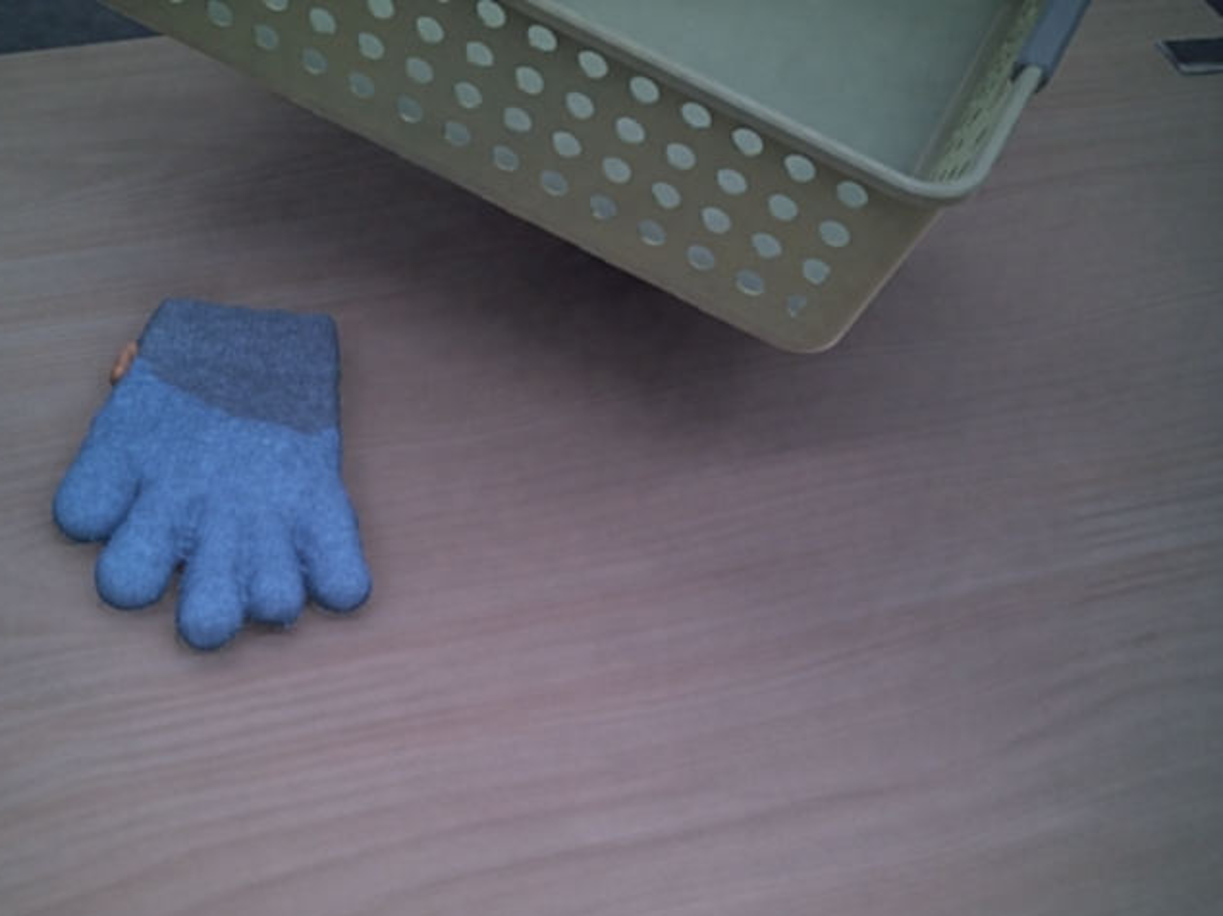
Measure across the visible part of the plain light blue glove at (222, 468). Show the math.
Actual size ~ 8.2 cm
Edge pixels: (56, 491), (343, 453)
Size in pixels = sqrt((343 - 56)**2 + (491 - 453)**2) = 290 px
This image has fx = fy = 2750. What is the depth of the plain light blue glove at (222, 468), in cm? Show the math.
Depth = focal length * actual size / size in pixels = 2750 * 8.2 / 290 = 77.8 cm
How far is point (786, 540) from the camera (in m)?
0.792
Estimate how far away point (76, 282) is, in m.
0.829
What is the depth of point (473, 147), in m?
0.747
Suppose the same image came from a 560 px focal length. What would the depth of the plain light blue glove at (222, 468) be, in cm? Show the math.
Depth = focal length * actual size / size in pixels = 560 * 8.2 / 290 = 15.8 cm
